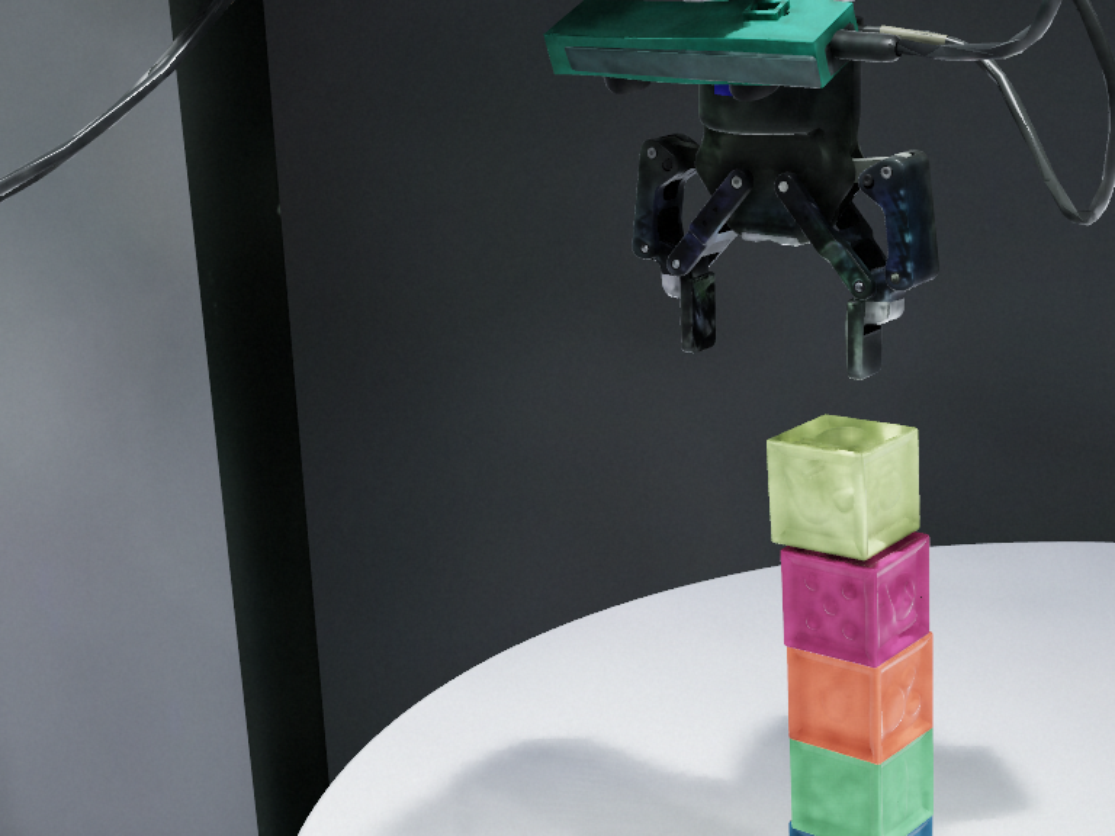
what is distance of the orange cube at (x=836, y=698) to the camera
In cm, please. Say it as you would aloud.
Ninety-five centimetres

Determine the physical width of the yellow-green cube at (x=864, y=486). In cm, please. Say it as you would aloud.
Eight centimetres

